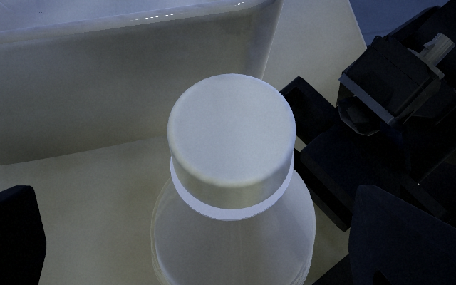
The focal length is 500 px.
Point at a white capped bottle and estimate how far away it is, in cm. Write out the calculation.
Position in the image: (206, 132)
Edge pixels: (231, 73), (231, 209)
Size in the image = 209 − 73 = 136 px
True size ≈ 3.3 cm
Depth = focal length × true size ÷ size in the image = 500 × 3.3 ÷ 136 = 12.1 cm
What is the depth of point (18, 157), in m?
0.354
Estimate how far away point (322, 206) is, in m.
0.290
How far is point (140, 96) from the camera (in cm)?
31.2
